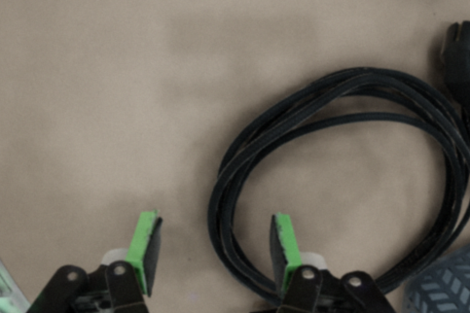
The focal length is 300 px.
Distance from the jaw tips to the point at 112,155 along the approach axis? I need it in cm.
2.0 cm

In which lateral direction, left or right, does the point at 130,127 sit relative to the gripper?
left

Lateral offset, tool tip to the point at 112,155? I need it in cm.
left: 5.8 cm

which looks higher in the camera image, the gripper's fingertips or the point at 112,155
the point at 112,155

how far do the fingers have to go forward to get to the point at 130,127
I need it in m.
0.022 m

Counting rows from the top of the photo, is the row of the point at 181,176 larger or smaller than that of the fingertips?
smaller

